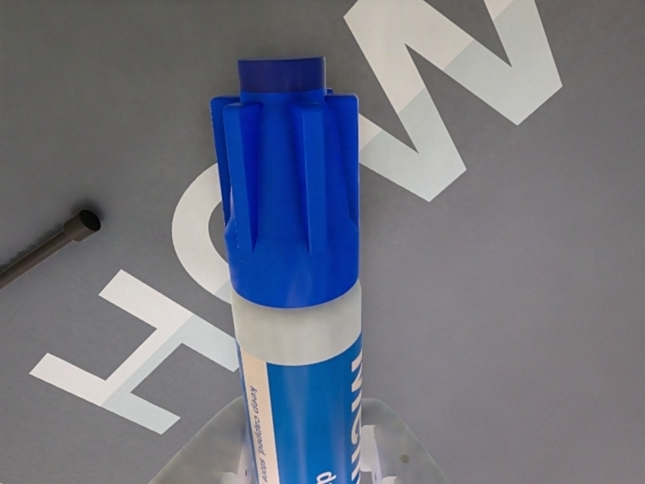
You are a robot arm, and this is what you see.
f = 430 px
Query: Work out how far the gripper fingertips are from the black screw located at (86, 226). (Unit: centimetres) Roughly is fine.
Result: about 5 centimetres
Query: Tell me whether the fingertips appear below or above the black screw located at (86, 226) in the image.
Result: below
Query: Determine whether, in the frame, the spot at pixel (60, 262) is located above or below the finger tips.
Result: above
